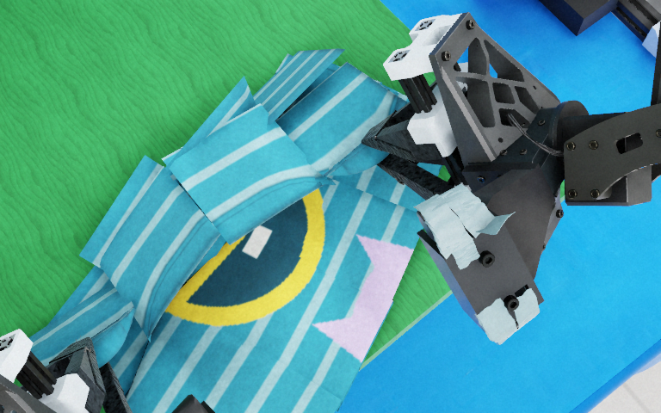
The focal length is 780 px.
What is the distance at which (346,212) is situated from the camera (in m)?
0.558

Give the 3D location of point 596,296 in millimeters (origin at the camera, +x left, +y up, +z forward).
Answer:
(-216, -73, 634)

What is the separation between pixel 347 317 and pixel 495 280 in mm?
188

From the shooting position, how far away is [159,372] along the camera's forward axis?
52.1 cm

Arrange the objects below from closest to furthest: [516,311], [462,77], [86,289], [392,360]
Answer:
1. [516,311]
2. [462,77]
3. [86,289]
4. [392,360]

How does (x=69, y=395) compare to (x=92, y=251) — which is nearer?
(x=69, y=395)

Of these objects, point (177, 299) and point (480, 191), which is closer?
point (480, 191)

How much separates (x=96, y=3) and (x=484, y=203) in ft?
1.416

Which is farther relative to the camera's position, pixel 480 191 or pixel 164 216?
pixel 164 216

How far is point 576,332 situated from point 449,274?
306 mm

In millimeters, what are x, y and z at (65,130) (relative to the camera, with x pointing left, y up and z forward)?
(206, 59, 605)

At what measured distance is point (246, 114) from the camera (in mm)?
538

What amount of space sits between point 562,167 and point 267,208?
19.4 cm

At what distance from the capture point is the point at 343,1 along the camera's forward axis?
2.080 feet

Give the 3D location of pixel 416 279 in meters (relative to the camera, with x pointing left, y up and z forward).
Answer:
(-0.060, -0.051, 0.548)

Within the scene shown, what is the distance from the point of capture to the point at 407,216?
0.556 metres

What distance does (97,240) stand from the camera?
53.5cm

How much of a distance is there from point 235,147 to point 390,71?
0.143 meters

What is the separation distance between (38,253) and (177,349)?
0.135 metres

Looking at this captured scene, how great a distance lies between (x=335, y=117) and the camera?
547mm

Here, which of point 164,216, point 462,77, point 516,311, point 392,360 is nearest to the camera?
point 516,311

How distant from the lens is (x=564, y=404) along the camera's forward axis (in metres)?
0.605

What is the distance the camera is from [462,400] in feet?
2.002
